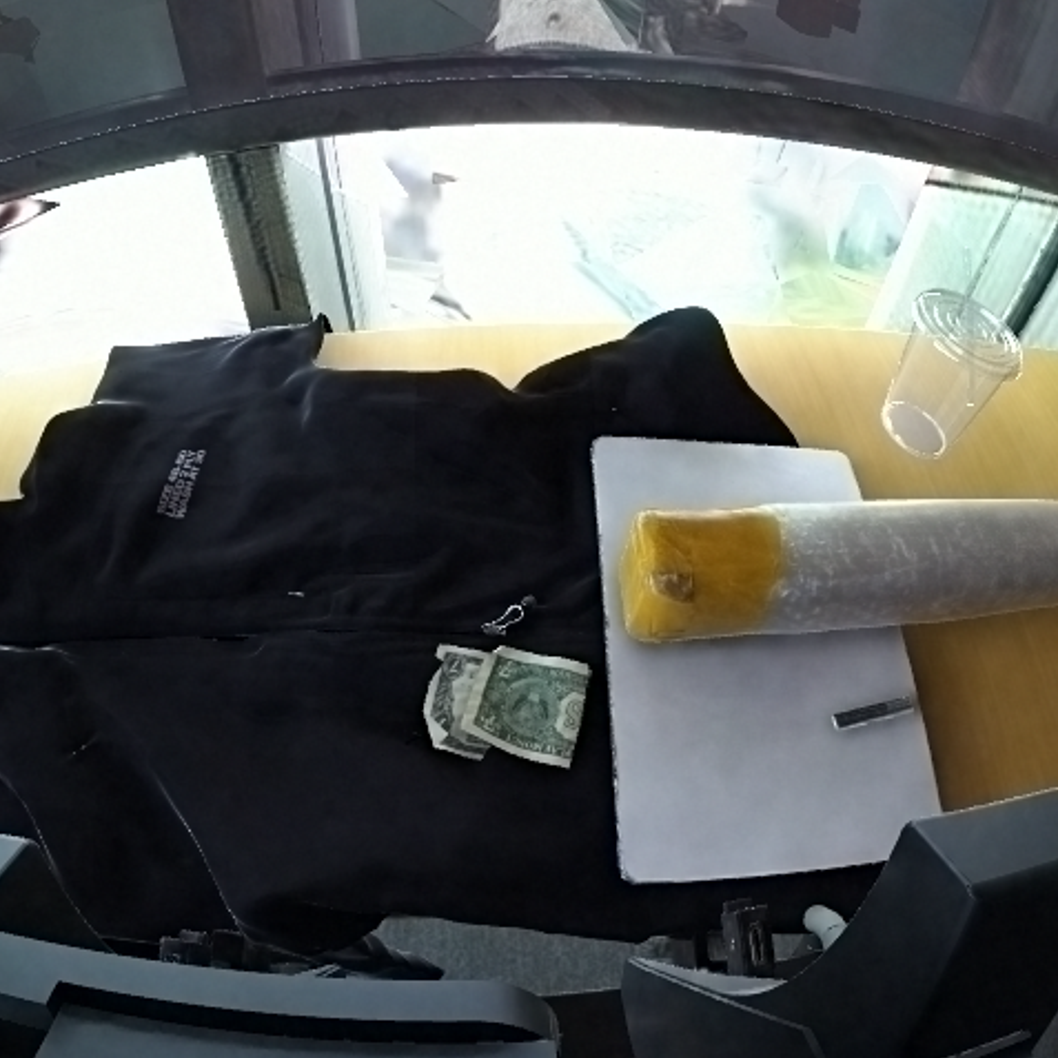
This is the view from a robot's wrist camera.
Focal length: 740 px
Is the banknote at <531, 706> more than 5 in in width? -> no
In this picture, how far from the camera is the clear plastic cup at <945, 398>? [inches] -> Depth: 18.3 in.
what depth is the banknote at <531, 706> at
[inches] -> Around 15.9 in.
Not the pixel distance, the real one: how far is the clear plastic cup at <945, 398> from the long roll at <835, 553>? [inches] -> Straight line: 8.0 in.
